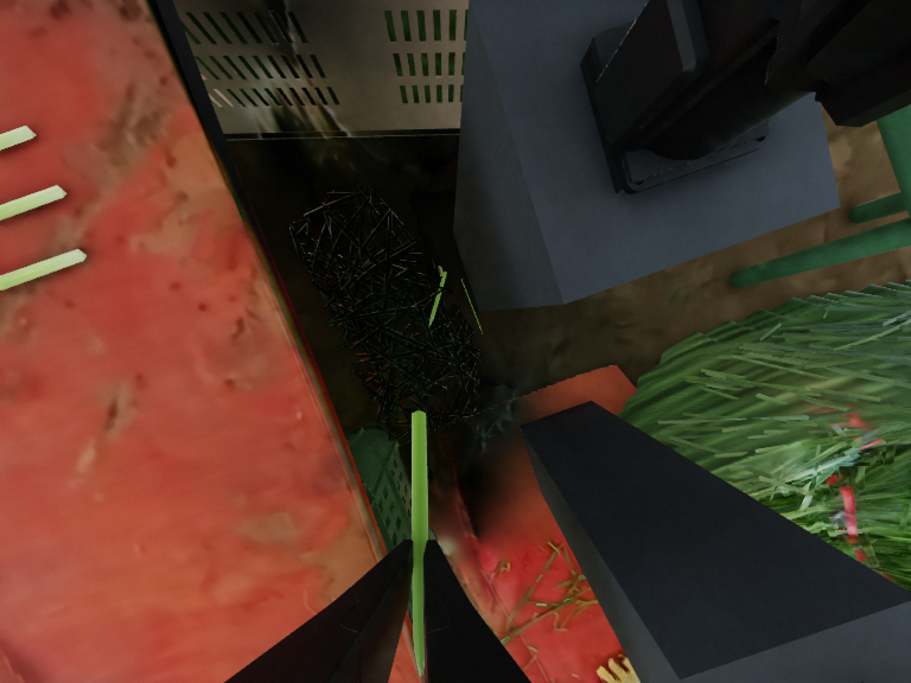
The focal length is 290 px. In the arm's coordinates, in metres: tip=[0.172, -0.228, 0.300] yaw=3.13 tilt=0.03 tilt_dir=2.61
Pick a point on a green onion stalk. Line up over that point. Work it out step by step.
Green onion stalk: pixel (34, 269)
Where the gripper would land: (441, 370)
Offset right in the picture: about -0.167 m
Offset up in the picture: about 0.113 m
Picture right, in the arm's axes = (cos(yaw), sin(yaw)) = (cos(3.13), sin(3.13)) = (-1.000, 0.012)
Picture up, in the arm's axes = (-sin(yaw), cos(yaw)) = (-0.012, -1.000)
Move = offset right * picture right + offset up * picture up = -0.167 * (-1.000, 0.012) + 0.113 * (-0.012, -1.000) = (0.166, -0.115) m
Target = tip + move = (0.172, -0.228) + (0.166, -0.115) = (0.338, -0.343) m
Distance to move = sqrt(0.166^2 + (-0.115)^2) = 0.202 m
Lined up before the move (within 0.02 m)? 0.202 >= 0.02, so no
